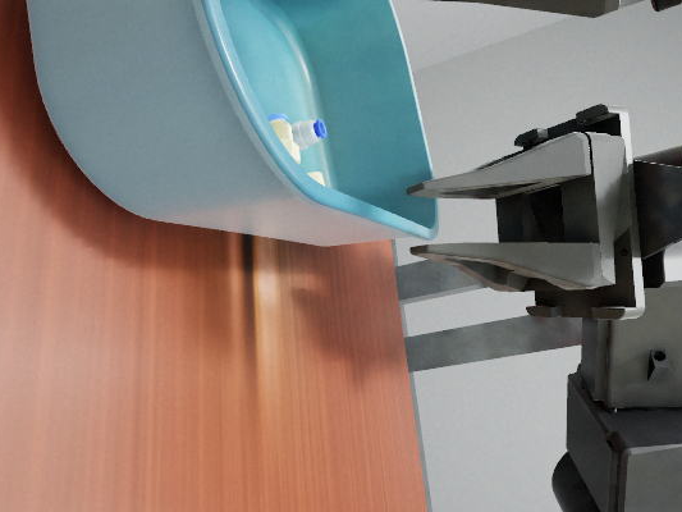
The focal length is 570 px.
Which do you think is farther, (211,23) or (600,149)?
(600,149)

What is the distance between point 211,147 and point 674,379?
1.261 feet

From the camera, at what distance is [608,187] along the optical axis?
0.265 meters

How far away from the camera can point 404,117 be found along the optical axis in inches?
13.89

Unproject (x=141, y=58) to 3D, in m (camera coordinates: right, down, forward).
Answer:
(-0.048, -0.048, 0.139)

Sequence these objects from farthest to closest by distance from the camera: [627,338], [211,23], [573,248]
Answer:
[627,338], [573,248], [211,23]

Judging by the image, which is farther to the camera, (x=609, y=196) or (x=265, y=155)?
(x=609, y=196)

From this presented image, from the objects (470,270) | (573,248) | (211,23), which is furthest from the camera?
(470,270)

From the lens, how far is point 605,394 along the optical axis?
41.6 cm

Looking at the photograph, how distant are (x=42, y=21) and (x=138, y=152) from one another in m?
0.045

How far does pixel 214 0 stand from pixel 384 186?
233mm

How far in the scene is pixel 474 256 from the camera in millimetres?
252

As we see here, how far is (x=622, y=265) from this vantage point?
271mm

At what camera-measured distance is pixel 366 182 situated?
0.355 meters

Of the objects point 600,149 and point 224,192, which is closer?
point 224,192

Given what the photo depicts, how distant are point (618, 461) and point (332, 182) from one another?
273 millimetres

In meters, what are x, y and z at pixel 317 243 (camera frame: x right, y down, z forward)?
(-0.012, -0.006, 0.304)

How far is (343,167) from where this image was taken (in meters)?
0.360

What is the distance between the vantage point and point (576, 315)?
297mm

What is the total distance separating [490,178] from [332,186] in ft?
0.420

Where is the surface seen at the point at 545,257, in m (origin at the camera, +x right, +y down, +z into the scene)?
(0.090, 0.001, 0.253)

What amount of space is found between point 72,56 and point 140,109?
24mm

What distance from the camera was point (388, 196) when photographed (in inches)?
13.72
